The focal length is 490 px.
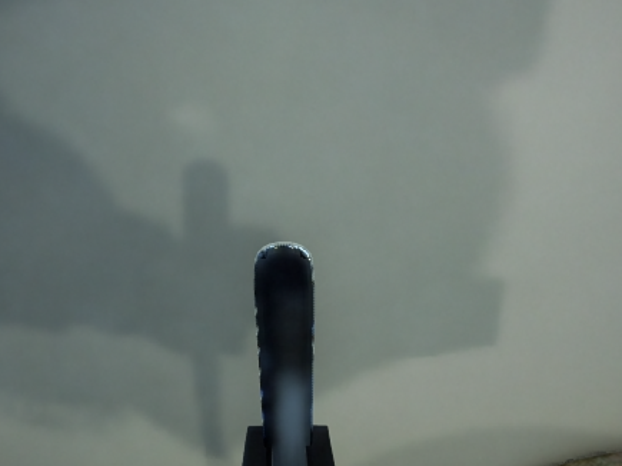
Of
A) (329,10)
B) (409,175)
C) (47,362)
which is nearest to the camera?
(329,10)

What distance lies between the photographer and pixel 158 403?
7.78 inches

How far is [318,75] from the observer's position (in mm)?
147

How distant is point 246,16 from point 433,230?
0.302ft

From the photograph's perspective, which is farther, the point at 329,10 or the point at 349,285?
the point at 349,285

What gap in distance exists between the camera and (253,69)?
0.145 metres

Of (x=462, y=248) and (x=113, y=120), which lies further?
(x=462, y=248)

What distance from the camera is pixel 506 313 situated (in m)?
0.186

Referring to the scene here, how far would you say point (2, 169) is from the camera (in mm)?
155

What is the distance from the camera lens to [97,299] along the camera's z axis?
0.177 meters

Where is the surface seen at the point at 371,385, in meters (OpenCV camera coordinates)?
(0.022, 0.058, 0.197)

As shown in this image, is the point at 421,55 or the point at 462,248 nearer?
the point at 421,55

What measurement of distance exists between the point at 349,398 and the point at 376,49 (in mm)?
131

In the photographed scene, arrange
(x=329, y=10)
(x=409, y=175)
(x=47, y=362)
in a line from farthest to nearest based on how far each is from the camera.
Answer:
(x=47, y=362) → (x=409, y=175) → (x=329, y=10)

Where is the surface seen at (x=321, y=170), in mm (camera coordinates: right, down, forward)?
(3, -20, 160)

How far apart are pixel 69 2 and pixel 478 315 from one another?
0.170 m

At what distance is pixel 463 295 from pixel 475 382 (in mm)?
40

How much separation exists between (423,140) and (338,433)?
123 millimetres

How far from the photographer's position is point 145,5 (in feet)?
0.446

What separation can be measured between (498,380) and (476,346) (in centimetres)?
1.9

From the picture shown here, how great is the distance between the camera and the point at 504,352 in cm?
19.3

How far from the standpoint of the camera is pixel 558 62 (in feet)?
0.487

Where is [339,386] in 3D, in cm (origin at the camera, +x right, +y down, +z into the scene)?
(1.0, 5.9, 19.7)
